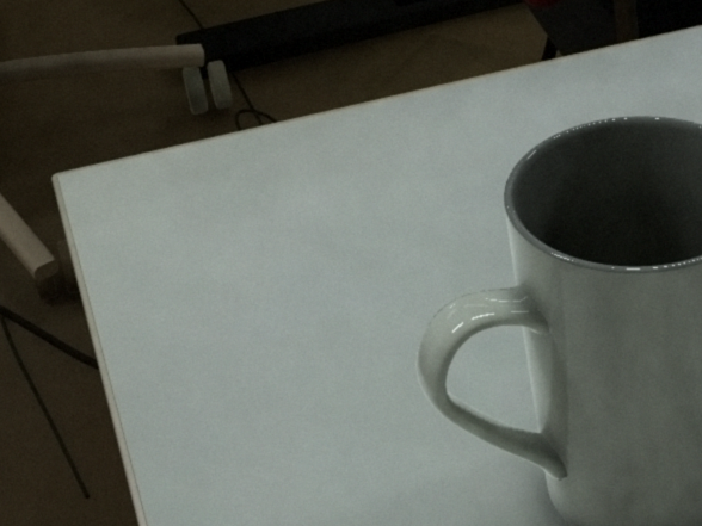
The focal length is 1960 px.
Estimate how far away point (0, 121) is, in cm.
221.6
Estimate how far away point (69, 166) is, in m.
2.137
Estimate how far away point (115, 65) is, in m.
2.127
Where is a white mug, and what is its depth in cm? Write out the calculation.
Pixel: (614, 375)
Edges: (570, 524), (610, 118)
Size in pixels = √((610 − 570)² + (524 − 118)²) = 408 px
True size ≈ 14.0 cm
Distance from the camera = focal length × true size / size in pixels = 1960 × 14.0 / 408 = 67.3 cm
